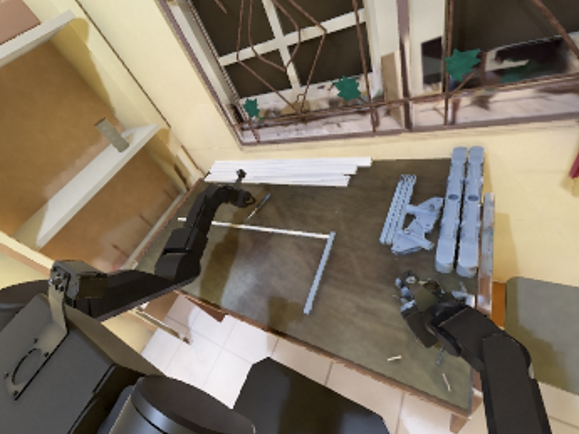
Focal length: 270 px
**Judging from the image, how far is the gray base bar seen at <469, 225> from the gray joint bracket seen at <427, 208>?**
About 11.3 centimetres

**How much farther off is the gray joint bracket seen at <427, 208> than the spot at <130, 275>?**
About 24.0 centimetres

**Answer this for the image: the spot at <323, 76> closer to the camera than the spot at <356, 315>? Reply YES or NO.**
NO

**Work out how far the spot at <356, 315> is from the spot at <323, 76>.**
About 79.3 centimetres

**Is the camera more than 100 centimetres away from the gray base bar seen at <469, 225>? Reply YES or NO.**
NO

**At what distance from the camera does the spot at <388, 349> appear?**
About 66.0 centimetres

**What's the distance to the spot at <239, 166> from the camera position?**
About 134.0 centimetres

**How much farther away does the spot at <323, 329> sit than the spot at <81, 359>?**
About 45.9 centimetres

